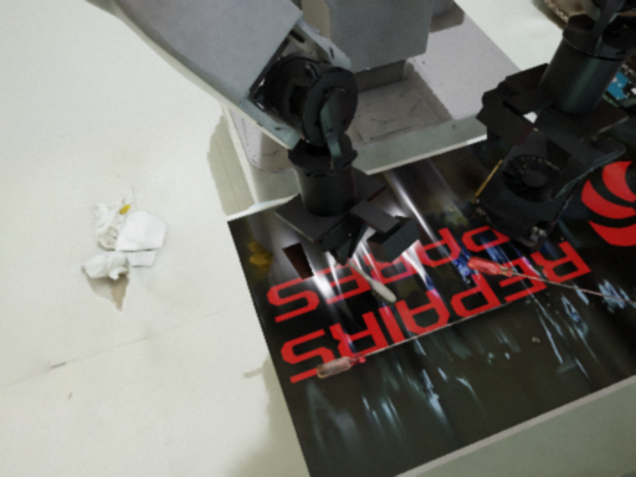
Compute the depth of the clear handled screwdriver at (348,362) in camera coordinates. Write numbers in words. five hundred fifty-three millimetres
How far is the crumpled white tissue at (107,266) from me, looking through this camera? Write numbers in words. nine hundred fifteen millimetres
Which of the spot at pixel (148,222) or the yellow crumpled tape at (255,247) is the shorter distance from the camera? the yellow crumpled tape at (255,247)
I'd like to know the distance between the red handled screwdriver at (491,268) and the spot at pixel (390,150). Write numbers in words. two hundred sixty-four millimetres
